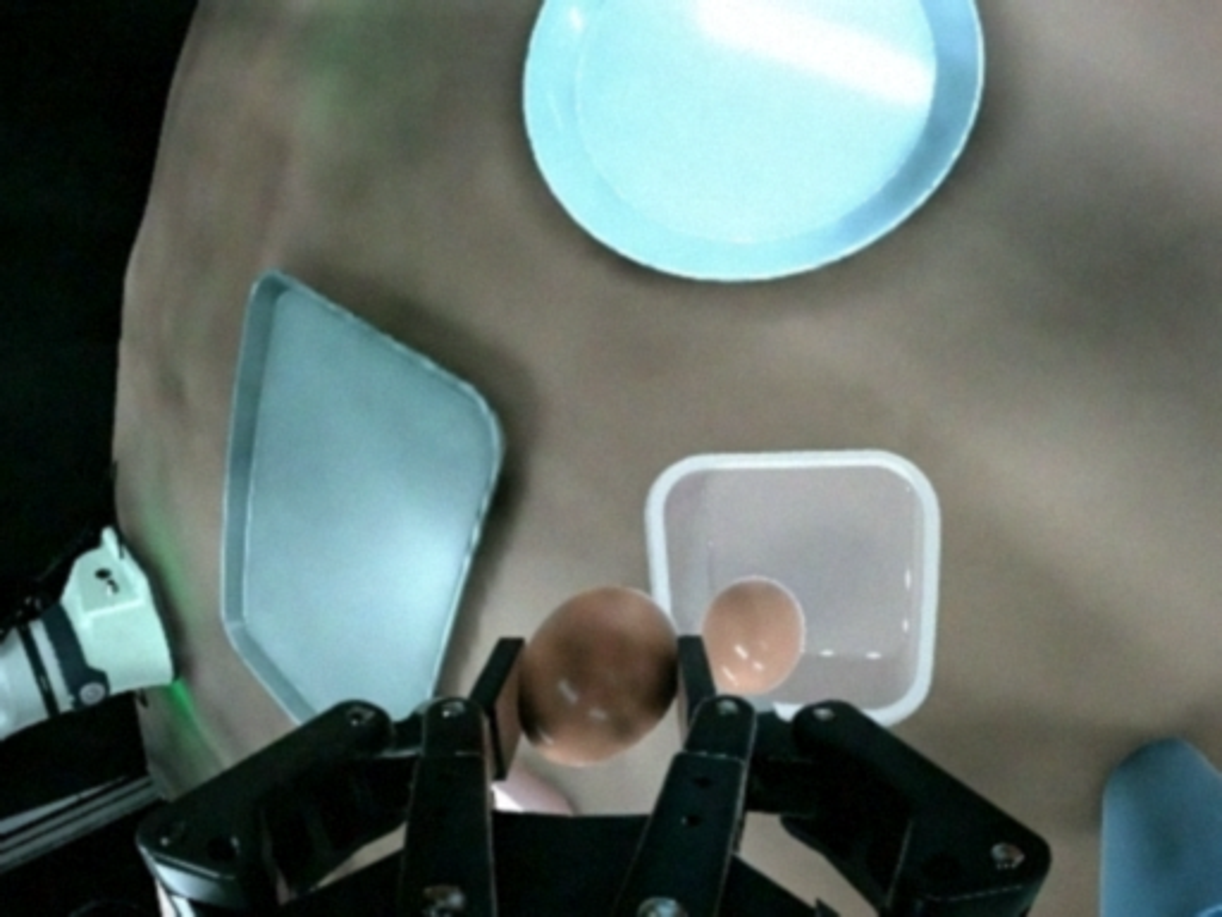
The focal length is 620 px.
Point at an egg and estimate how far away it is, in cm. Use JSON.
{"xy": [600, 691], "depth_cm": 13.4}
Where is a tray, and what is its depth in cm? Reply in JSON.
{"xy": [306, 571], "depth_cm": 41.1}
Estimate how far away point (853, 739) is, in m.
0.096
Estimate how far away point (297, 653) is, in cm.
44.3
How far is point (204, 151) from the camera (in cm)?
42.6
